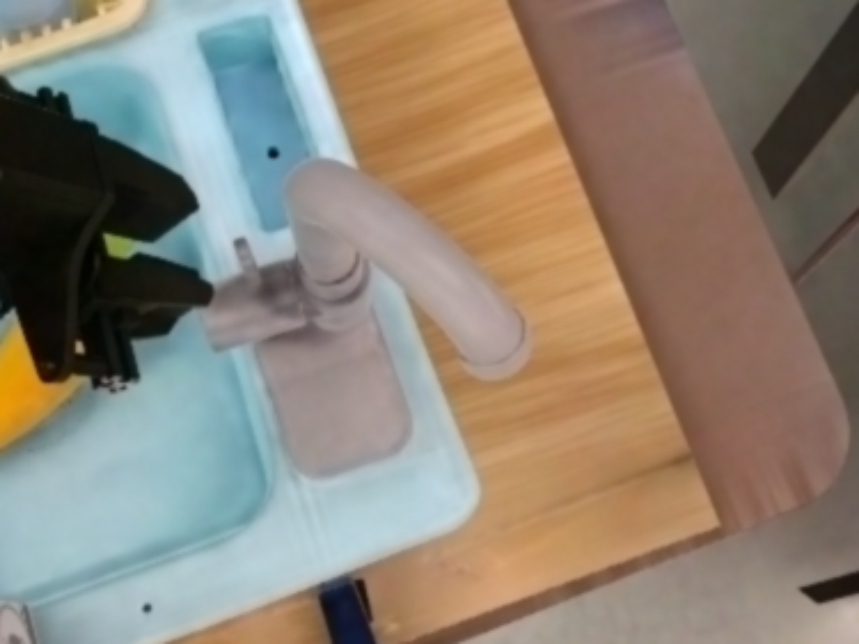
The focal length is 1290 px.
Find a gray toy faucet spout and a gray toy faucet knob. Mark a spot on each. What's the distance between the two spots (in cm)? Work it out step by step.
Gray toy faucet spout: at (331, 205), depth ≈ 35.1 cm
Gray toy faucet knob: at (243, 308), depth ≈ 45.0 cm
Difference across the image ≈ 4.7 cm
Depth difference = 45.0 - 35.1 = 9.9 cm
Total distance = √(difference across the image² + depth difference²) = √(4.7² + 9.9²) = 11.0 cm
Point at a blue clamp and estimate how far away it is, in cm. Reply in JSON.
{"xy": [356, 615], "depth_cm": 51.7}
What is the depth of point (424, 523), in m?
0.482
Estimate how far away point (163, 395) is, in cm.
55.2
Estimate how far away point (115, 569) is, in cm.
52.9
